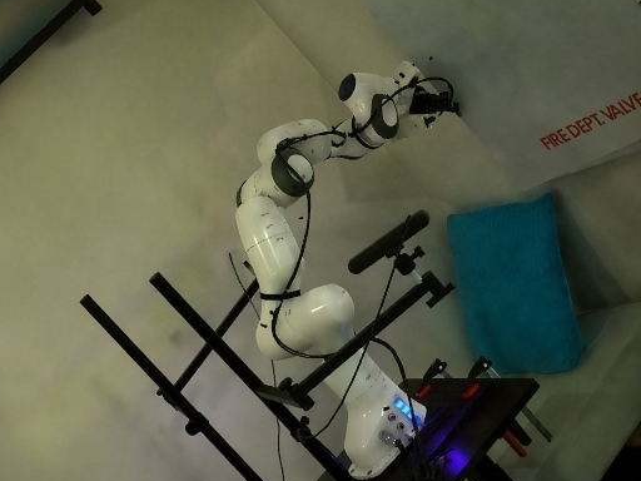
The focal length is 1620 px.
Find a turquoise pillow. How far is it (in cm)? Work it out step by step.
Location: (493, 279)
Edge pixels: (496, 205), (533, 373)
Size in pixels = √((533 − 496)² + (373 − 205)²) = 172 px
Actual size ≈ 46.8 cm
Distance from the camera = focal length × actual size / size in pixels = 1620 × 46.8 / 172 = 440.8 cm
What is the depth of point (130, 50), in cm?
433.0
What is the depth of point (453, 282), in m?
4.68
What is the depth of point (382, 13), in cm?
402.4
